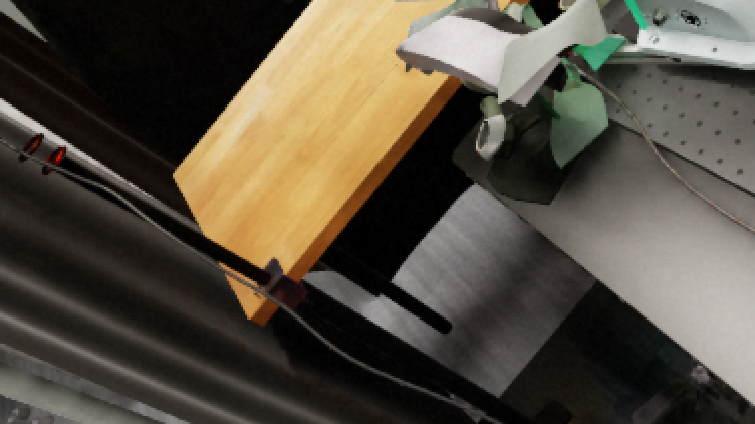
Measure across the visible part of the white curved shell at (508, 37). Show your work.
Real size ≈ 20.5 cm
Endpoints: (451, 2), (602, 96)
Apparent size = √((602 - 451)² + (96 - 2)²) = 178 px
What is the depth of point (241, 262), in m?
1.062
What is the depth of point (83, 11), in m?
1.548
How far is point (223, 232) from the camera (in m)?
1.280
